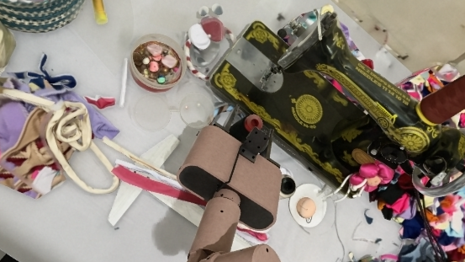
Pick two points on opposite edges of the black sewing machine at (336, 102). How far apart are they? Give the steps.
True size ≈ 48.5 cm
Edge pixels: (246, 29), (449, 193)
Apparent size = √((449 − 246)² + (193 − 29)²) = 261 px
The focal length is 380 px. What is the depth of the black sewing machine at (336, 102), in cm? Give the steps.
Depth = focal length × true size ÷ apparent size = 380 × 48.5 ÷ 261 = 70.6 cm
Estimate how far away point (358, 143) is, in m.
0.73
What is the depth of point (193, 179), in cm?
50.7
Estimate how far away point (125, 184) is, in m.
0.68
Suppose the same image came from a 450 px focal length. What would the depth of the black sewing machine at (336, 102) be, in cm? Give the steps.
Depth = focal length × true size ÷ apparent size = 450 × 48.5 ÷ 261 = 83.6 cm
